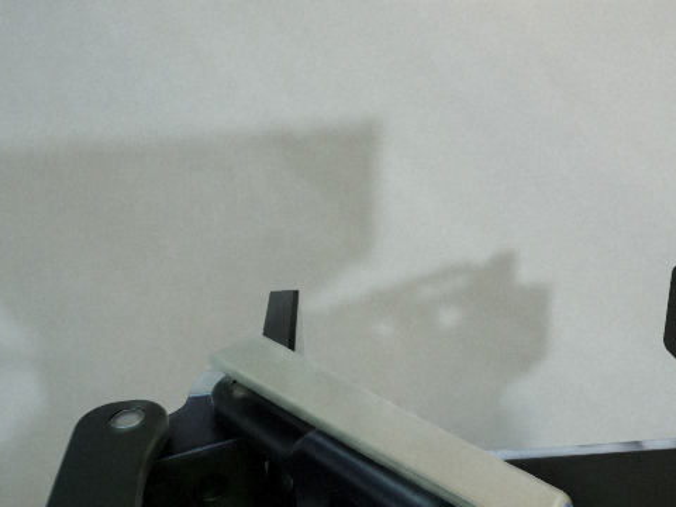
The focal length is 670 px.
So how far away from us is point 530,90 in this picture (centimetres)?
21.1cm
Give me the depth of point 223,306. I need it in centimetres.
23.2cm
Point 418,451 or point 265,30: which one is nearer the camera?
Point 418,451
